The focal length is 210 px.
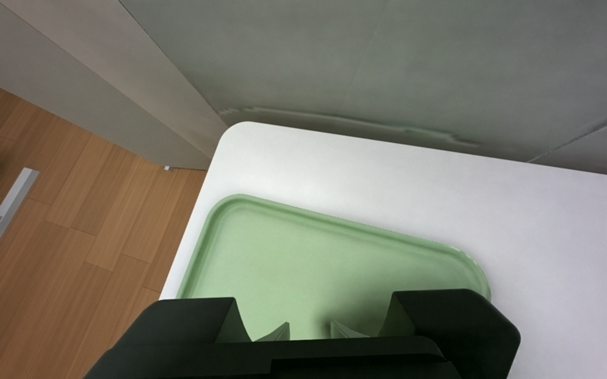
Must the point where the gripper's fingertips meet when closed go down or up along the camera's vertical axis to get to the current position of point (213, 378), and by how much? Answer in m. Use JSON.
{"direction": "up", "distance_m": 0.063}

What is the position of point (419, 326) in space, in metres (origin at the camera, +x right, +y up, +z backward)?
(0.022, -0.026, -0.040)

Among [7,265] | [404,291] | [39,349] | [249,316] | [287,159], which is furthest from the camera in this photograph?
[7,265]

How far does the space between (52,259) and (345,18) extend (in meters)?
1.71

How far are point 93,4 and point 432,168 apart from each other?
0.37m

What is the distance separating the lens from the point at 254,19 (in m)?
0.16

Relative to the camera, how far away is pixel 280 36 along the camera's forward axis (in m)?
0.17

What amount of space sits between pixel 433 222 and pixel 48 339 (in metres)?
1.67

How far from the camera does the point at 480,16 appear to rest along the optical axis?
12.6cm

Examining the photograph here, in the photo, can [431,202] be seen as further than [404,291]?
Yes

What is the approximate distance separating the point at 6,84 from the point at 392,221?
102.0 centimetres

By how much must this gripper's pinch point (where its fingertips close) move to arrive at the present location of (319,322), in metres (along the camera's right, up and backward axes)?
(0.010, -0.028, -0.049)

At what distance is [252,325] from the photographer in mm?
197

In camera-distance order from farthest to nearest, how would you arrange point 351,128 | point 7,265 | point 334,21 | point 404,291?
point 7,265
point 351,128
point 334,21
point 404,291

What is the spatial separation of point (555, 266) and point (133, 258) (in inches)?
54.66

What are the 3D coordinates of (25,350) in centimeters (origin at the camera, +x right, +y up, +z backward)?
(-129.7, -75.2, -98.8)

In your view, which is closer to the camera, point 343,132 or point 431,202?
point 431,202

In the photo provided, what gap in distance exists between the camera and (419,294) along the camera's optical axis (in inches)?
1.84

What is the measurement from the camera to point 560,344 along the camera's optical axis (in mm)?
165

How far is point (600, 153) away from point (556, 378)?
197 mm

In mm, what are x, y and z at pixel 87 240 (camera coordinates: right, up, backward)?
(-1131, -266, -1104)

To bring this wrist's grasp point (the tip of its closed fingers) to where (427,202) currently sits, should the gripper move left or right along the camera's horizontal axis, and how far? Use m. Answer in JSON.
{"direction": "right", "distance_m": 0.117}

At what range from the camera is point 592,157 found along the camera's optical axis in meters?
0.20

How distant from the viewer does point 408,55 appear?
16.1cm

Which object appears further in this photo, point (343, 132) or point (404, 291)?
point (343, 132)

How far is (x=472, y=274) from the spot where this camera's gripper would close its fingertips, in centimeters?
14.2

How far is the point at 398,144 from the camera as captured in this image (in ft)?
0.75
